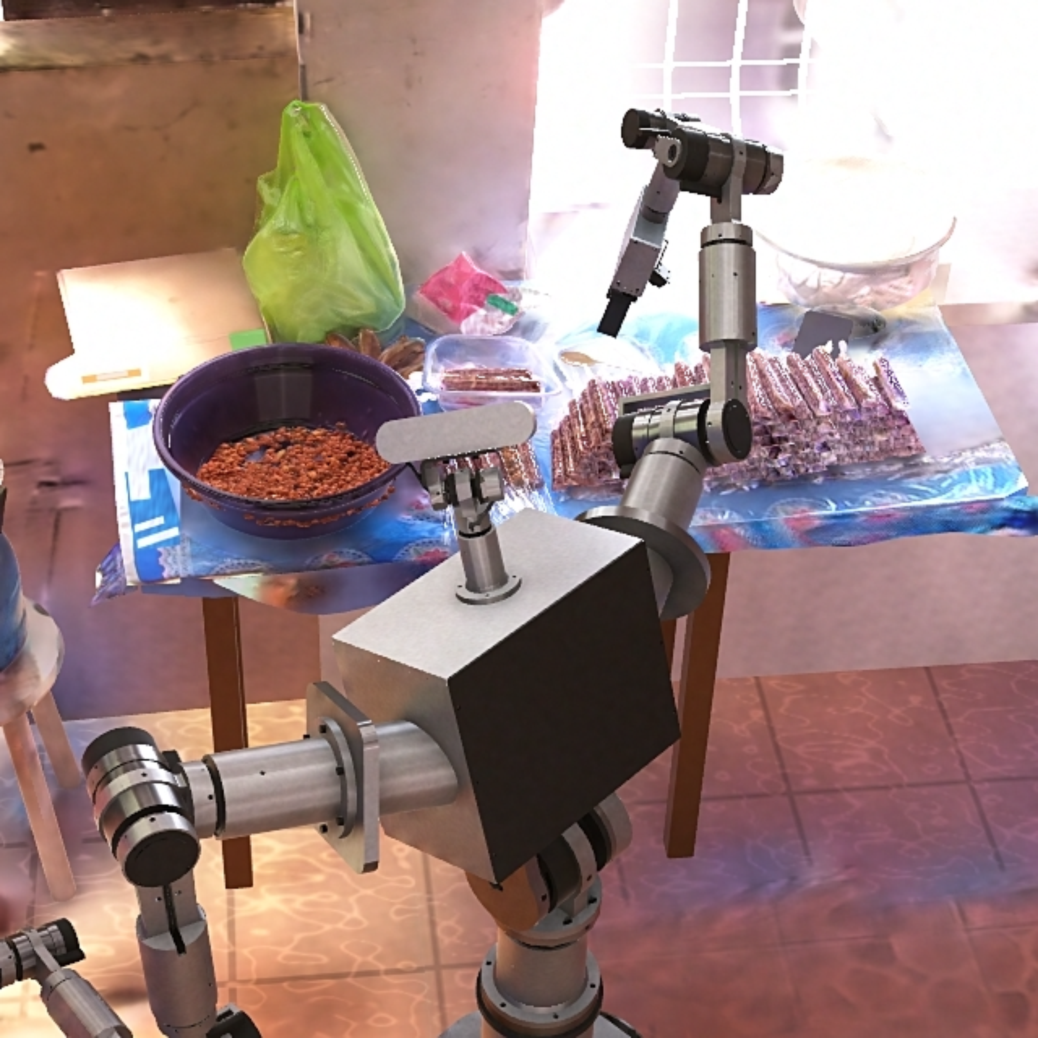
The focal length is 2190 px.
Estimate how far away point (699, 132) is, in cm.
250.8
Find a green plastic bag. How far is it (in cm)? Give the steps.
Pixel: (328, 263)
Edges: (245, 251), (374, 201)
Apparent size = sqrt((374 - 245)**2 + (251 - 201)**2) = 138 px
Actual size ~ 19.4 cm
Depth = focal length * actual size / apparent size = 2190 * 19.4 / 138 = 307.9 cm
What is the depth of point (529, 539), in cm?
226.9
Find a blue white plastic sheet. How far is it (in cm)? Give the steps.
Pixel: (143, 534)
Edges: (115, 494), (179, 490)
Apparent size = sqrt((179 - 115)**2 + (494 - 490)**2) = 64 px
Actual size ~ 8.3 cm
Depth = focal length * actual size / apparent size = 2190 * 8.3 / 64 = 284.0 cm
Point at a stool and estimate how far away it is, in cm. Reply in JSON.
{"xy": [36, 662], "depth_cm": 328.8}
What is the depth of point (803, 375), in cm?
289.6
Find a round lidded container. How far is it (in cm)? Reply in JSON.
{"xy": [829, 211], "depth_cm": 321.2}
